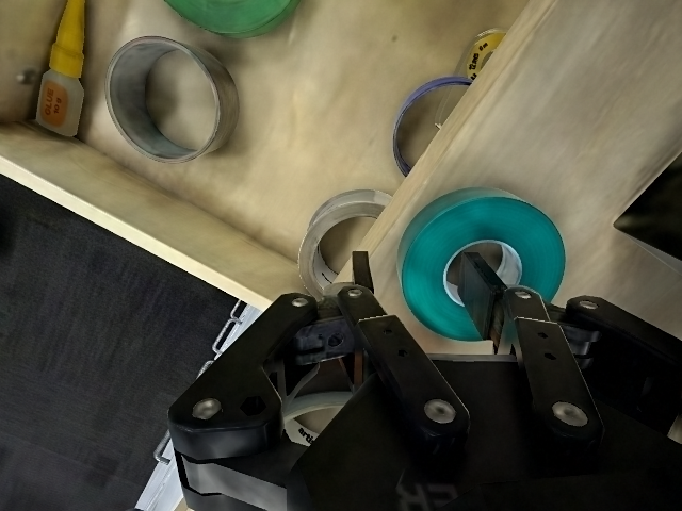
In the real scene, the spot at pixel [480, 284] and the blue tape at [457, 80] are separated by 179 mm, point to point.
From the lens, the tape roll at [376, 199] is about 295 mm away.
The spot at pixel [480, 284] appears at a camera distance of 143 mm.
